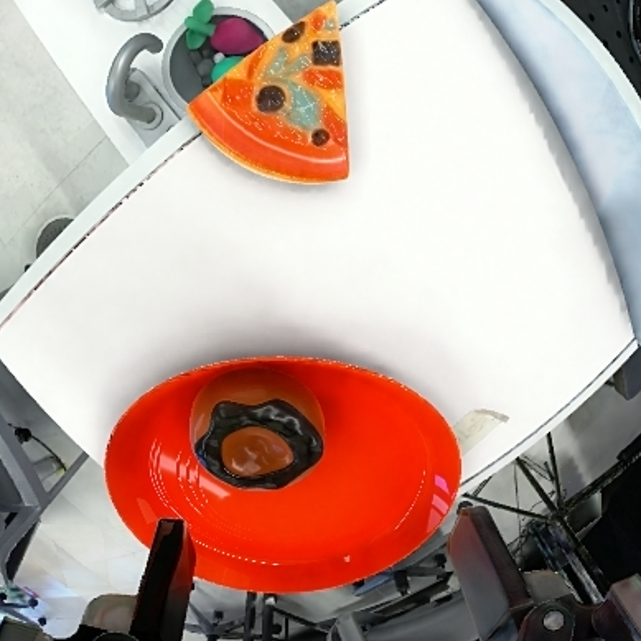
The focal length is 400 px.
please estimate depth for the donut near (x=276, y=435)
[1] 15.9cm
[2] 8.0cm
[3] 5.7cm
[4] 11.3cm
[1]
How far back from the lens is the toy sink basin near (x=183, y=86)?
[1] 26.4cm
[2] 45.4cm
[2]
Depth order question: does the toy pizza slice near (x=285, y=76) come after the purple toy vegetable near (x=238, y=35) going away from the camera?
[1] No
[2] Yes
[1]
